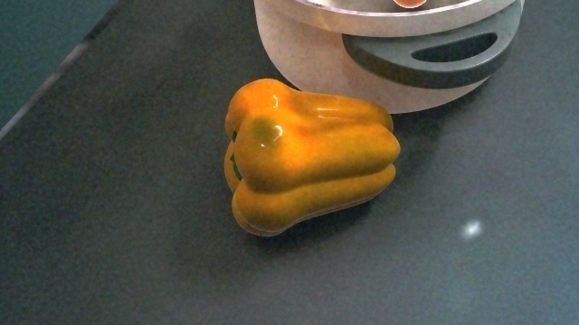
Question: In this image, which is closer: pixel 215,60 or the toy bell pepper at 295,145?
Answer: Of pixel 215,60 and the toy bell pepper at 295,145, nearest the camera position is the toy bell pepper at 295,145.

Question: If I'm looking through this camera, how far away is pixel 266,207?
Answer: The z-distance from the camera to pixel 266,207 is 21.4 centimetres.

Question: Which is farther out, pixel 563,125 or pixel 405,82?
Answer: Between pixel 563,125 and pixel 405,82, the one lying at greater depth is pixel 563,125.

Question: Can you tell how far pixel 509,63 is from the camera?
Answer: The camera is separated from pixel 509,63 by 29.0 centimetres.

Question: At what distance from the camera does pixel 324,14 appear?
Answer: As far as I can tell, pixel 324,14 is 23.1 centimetres from the camera.

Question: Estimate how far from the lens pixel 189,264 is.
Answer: The z-distance from the camera to pixel 189,264 is 23.7 centimetres.

